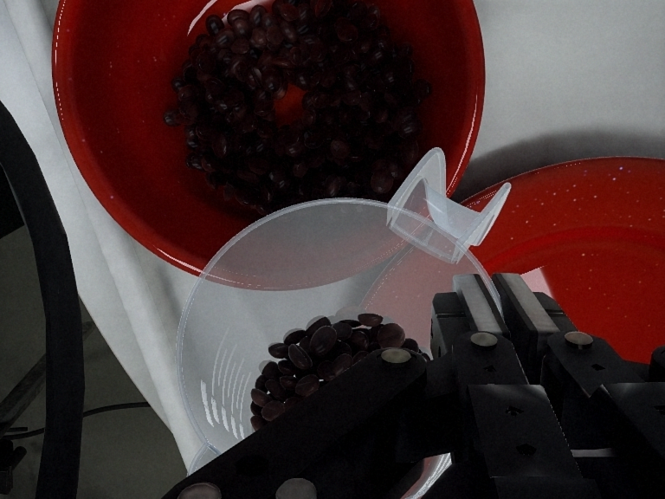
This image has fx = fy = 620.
The distance from the camera to the point at (618, 24) is 0.278 meters.
The distance between the lens and the point at (29, 454) is 1.217 meters.
The distance from the camera to the point at (437, 90) is 0.256 meters.
Comparing how far the point at (338, 178) and the point at (490, 307) are from the camera, the nearer is the point at (490, 307).
The distance between the lens and the point at (429, 51) is 0.256 meters.
Measured from the camera, the point at (533, 311) is 0.142 meters away.
